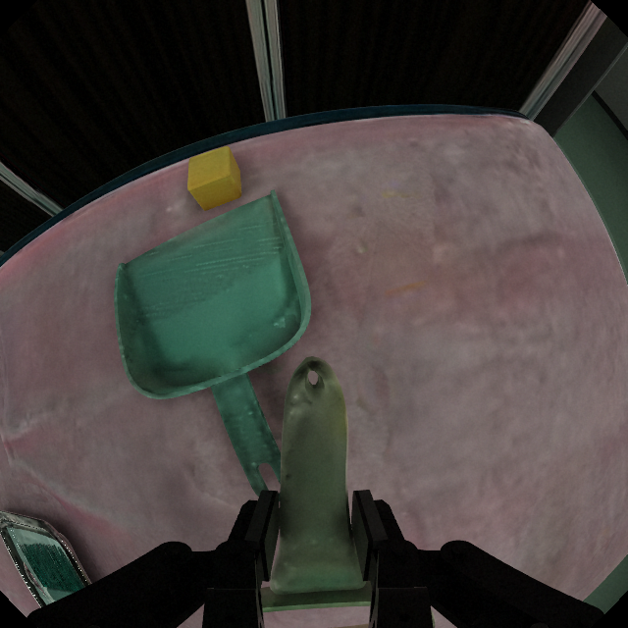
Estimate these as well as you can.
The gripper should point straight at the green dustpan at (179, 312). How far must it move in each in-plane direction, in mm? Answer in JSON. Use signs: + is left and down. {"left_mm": 101, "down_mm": -91}
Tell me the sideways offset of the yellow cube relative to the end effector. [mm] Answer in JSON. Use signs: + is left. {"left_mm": 81}
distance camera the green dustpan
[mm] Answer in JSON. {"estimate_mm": 197}
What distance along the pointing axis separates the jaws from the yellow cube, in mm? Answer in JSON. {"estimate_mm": 90}
